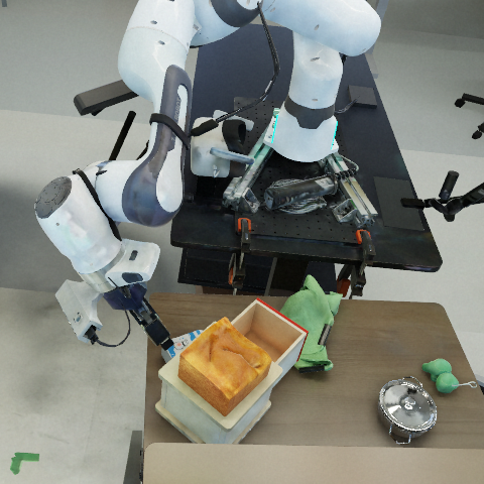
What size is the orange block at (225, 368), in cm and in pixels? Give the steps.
True size ≈ 11.6 cm
Edges: (196, 338), (249, 392)
Size in the image = √((249 - 196)² + (392 - 338)²) = 76 px
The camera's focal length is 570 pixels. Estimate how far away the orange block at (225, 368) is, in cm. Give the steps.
Distance from the camera = focal length × true size / size in the image = 570 × 11.6 / 76 = 87.0 cm
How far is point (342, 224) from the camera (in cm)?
129.7
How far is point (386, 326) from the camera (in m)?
1.169
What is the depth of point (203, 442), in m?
0.941
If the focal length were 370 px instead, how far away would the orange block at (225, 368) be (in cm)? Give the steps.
Distance from the camera = focal length × true size / size in the image = 370 × 11.6 / 76 = 56.5 cm
